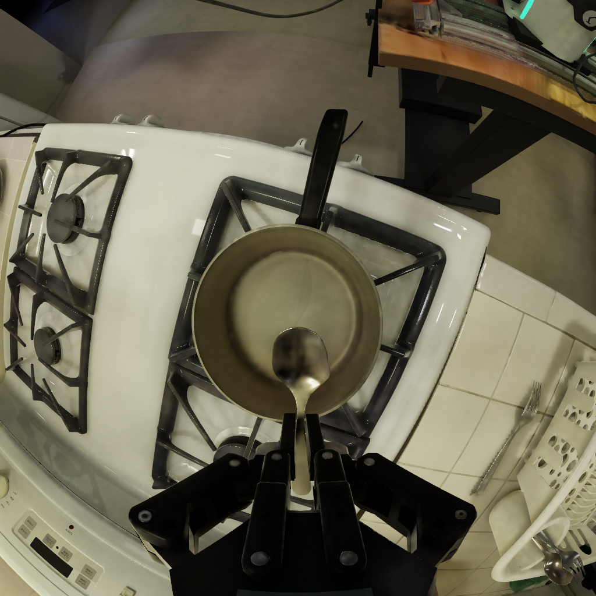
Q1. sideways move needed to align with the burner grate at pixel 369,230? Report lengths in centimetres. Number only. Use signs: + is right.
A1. 7.1

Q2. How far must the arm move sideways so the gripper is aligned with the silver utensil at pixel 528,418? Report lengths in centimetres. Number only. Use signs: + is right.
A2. 28.9

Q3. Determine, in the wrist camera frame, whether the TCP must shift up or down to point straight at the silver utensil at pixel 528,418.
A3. down

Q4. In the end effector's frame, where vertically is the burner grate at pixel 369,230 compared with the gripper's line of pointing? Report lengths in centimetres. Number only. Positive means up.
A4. 12.5

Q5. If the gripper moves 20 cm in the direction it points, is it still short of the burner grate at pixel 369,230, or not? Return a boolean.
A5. false

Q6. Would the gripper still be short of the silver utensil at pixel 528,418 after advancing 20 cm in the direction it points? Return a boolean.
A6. false

